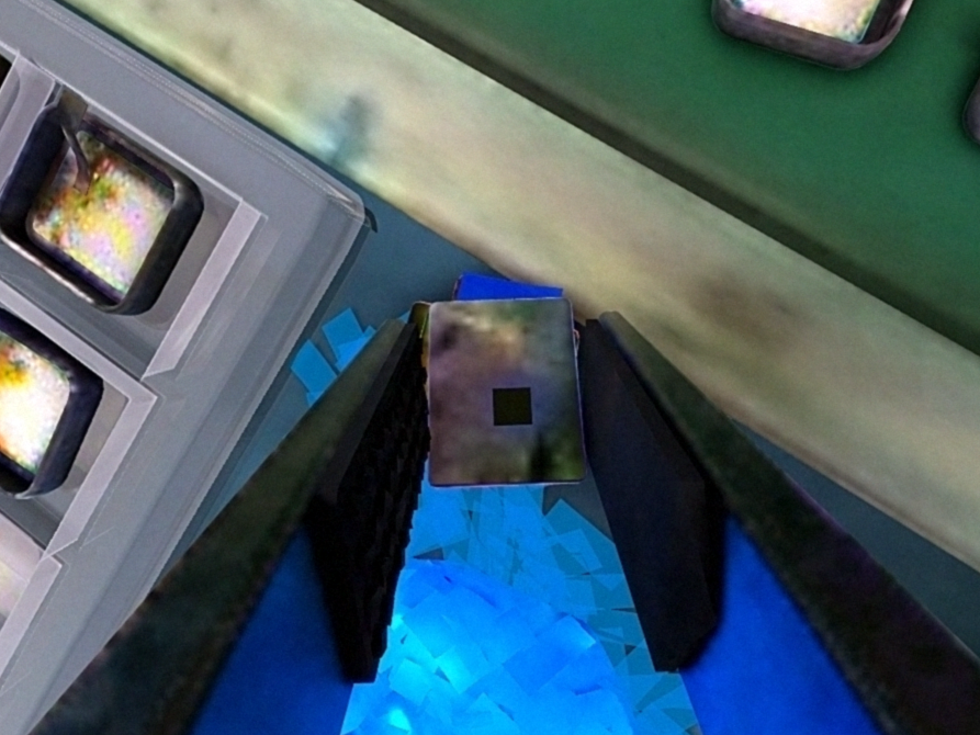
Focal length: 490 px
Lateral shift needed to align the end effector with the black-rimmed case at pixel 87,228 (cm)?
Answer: Left: 10.7 centimeters
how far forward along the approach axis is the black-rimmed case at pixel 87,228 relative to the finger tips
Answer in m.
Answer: 0.048 meters
